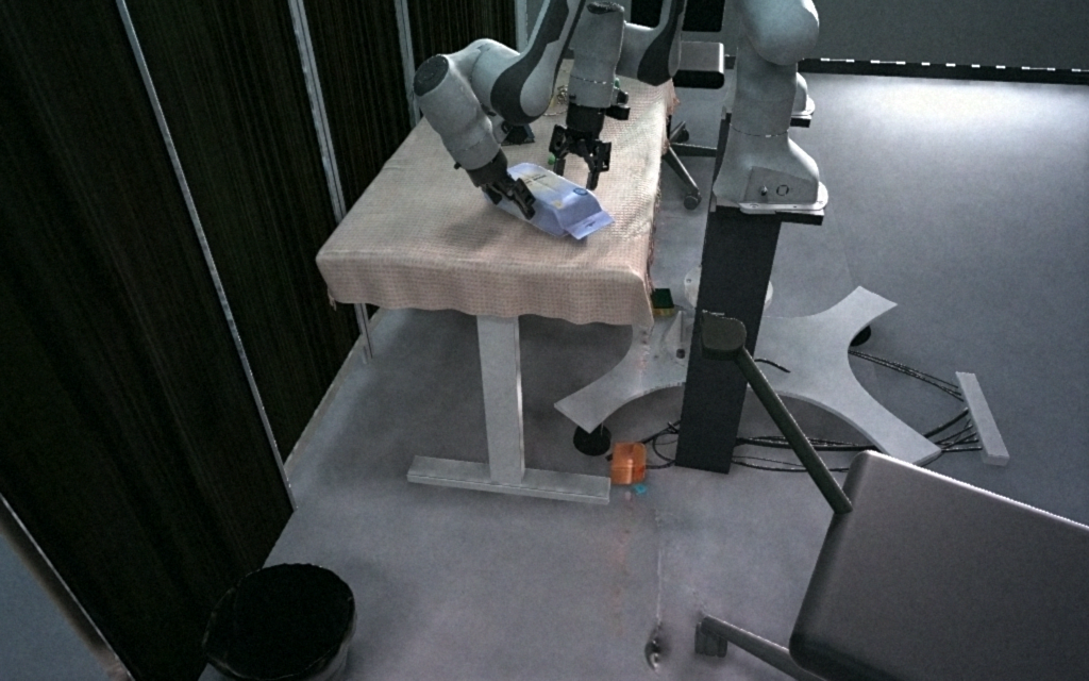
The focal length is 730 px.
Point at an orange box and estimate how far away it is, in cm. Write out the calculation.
Location: (629, 455)
Opposite edges: (628, 442), (628, 484)
Apparent size = 484 − 442 = 42 px
True size ≈ 10.7 cm
Depth = focal length × true size / apparent size = 730 × 10.7 / 42 = 186.0 cm
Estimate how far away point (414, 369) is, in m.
2.245
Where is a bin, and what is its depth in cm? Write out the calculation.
Location: (317, 605)
Opposite edges: (208, 621), (356, 621)
Apparent size = 356 − 208 = 148 px
True size ≈ 27.7 cm
Depth = focal length × true size / apparent size = 730 × 27.7 / 148 = 136.6 cm
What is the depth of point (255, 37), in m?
1.502
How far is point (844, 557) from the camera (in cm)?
109.7
